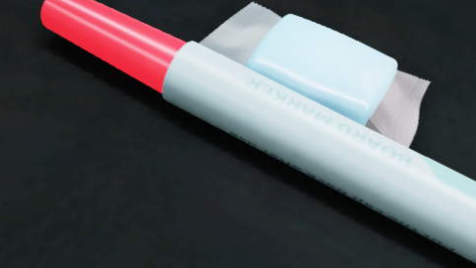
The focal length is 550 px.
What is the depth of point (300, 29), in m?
0.170
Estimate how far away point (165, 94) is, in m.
0.145
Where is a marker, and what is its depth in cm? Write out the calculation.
Pixel: (261, 114)
Edges: (350, 197), (381, 135)
Size in pixels = √((381 − 350)² + (197 − 135)²) = 69 px
Real size ≈ 1.7 cm
Distance from the camera = focal length × real size ÷ size in pixels = 550 × 1.7 ÷ 69 = 13.6 cm
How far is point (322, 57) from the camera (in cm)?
16.2
